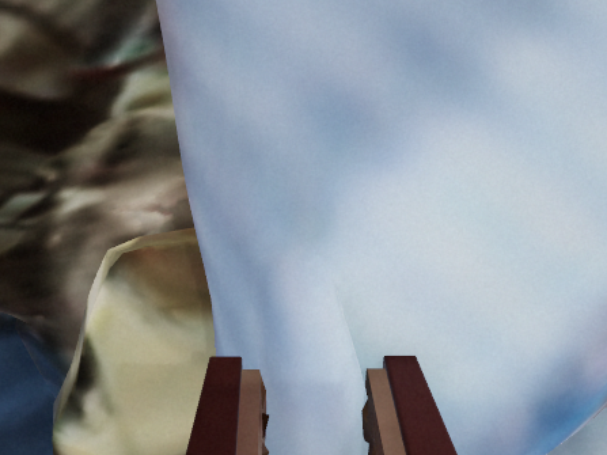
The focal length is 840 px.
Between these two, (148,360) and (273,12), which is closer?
(273,12)

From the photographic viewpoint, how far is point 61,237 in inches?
6.77

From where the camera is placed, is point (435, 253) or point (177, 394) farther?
point (177, 394)

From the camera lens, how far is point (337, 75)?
92mm

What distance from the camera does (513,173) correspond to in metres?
0.09

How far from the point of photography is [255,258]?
9.6 centimetres

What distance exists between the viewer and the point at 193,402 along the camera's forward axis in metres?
0.15

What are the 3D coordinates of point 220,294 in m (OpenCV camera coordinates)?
(-0.010, 0.008, 0.105)

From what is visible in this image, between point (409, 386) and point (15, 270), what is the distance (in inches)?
4.51

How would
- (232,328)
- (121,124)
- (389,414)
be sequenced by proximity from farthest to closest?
(121,124) > (232,328) > (389,414)

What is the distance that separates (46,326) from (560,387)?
14.2cm

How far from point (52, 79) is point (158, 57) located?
0.054 feet

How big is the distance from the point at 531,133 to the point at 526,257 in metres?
0.01

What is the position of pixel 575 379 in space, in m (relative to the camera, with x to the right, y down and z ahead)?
(0.030, 0.017, 0.093)

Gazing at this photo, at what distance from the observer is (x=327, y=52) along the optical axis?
92 mm

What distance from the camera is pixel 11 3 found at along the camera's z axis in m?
0.10

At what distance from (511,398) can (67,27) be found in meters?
0.07

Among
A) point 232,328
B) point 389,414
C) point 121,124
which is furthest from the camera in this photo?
point 121,124

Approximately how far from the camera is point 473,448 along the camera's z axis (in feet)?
0.31

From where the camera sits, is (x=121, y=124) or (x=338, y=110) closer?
(x=338, y=110)

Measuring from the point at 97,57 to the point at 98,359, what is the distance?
61mm

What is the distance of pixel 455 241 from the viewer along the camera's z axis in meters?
0.09

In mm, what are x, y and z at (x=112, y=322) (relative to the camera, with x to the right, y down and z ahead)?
(-34, 17, 149)
